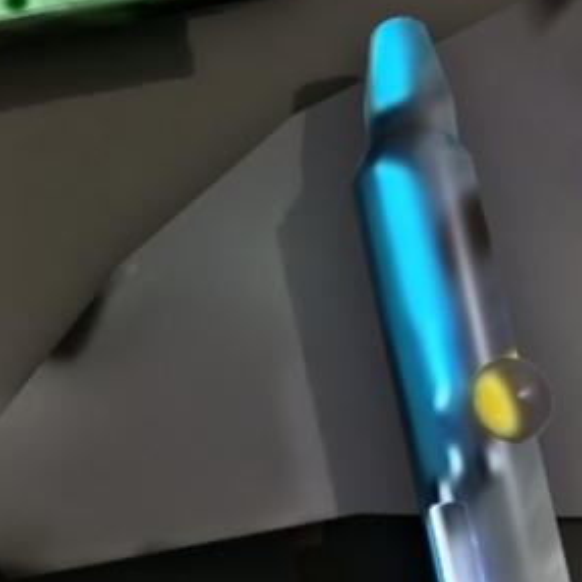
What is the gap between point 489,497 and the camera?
147 mm

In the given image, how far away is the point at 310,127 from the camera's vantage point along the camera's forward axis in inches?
7.16

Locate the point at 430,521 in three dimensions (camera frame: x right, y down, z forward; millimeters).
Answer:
(21, 35, 147)

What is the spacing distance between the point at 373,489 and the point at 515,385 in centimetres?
3.5

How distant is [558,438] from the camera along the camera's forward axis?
168mm

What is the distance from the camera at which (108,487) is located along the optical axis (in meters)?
0.168

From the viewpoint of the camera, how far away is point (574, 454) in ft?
0.551

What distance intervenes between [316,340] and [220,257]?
23 millimetres

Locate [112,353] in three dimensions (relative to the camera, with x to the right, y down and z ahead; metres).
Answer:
(-0.032, 0.011, 0.173)

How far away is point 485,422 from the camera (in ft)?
0.484

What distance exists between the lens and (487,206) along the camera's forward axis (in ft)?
0.584

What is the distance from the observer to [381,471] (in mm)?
168

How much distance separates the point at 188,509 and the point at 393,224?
0.060 m

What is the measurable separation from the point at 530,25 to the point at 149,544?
119 millimetres

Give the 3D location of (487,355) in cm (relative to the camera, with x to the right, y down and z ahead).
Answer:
(3.1, 1.0, 15.2)

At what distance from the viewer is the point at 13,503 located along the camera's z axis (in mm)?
168

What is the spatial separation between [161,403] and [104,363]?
13 millimetres
